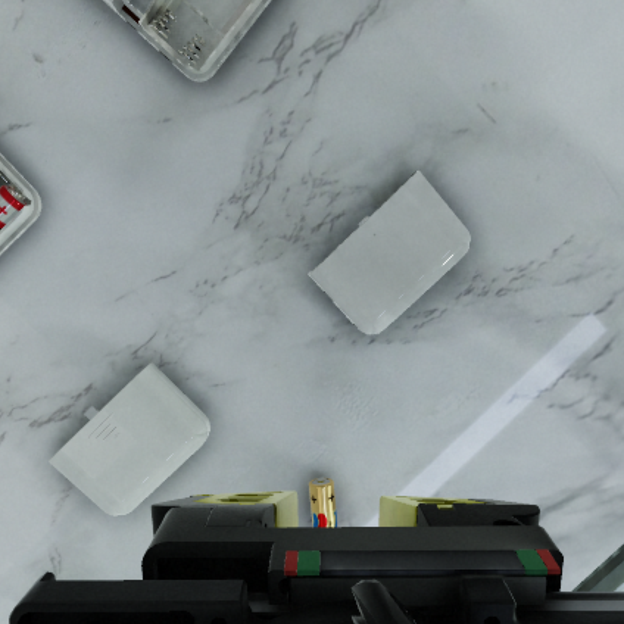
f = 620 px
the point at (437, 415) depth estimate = 10 inches.
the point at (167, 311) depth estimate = 9 inches.
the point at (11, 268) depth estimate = 9 inches.
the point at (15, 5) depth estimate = 9 inches.
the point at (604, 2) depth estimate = 9 inches.
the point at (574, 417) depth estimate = 10 inches.
